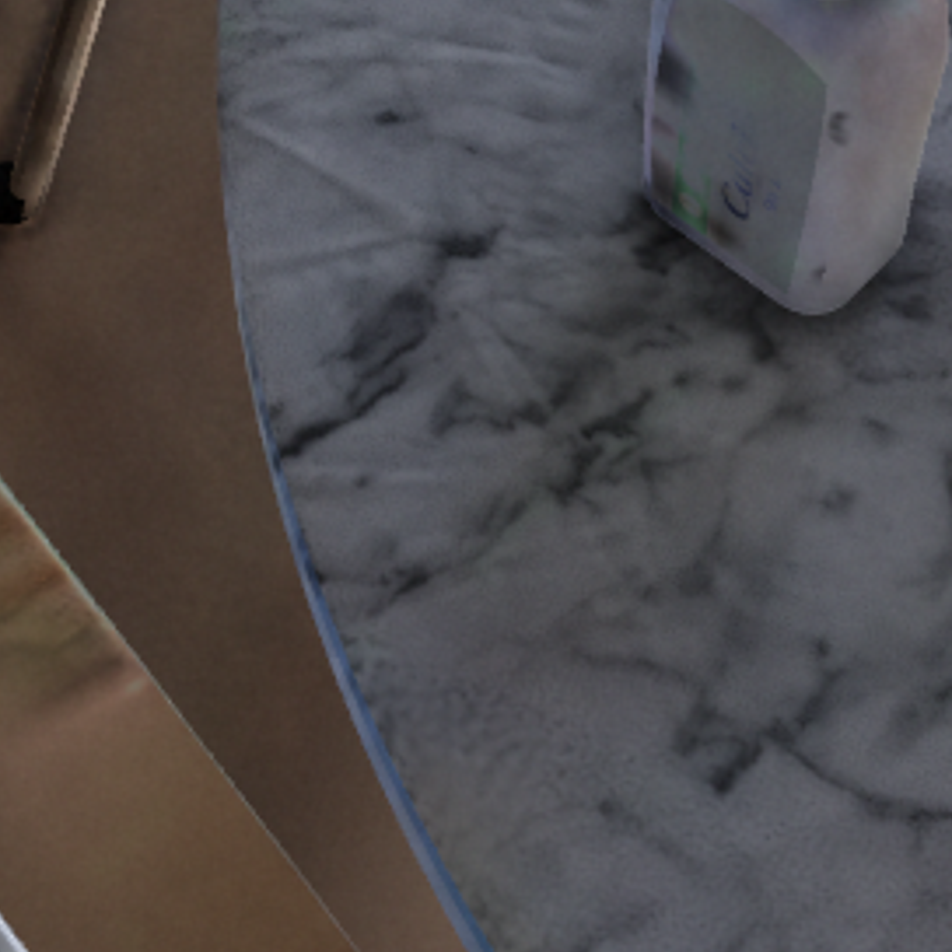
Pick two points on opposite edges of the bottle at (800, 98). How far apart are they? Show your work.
Physical size ≈ 6.4 cm
Edges: (648, 61), (927, 129)
Size in the image = √((927 - 648)² + (129 - 61)²) = 287 px
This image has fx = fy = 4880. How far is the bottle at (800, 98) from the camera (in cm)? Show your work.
Depth = focal length · physical size / size in the image = 4880 · 6.4 / 287 = 108.8 cm
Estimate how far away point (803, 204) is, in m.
1.078
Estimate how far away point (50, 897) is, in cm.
107.0
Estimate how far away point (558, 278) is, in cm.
112.4
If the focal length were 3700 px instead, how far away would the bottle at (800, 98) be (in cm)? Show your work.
Depth = focal length · physical size / size in the image = 3700 · 6.4 / 287 = 82.5 cm
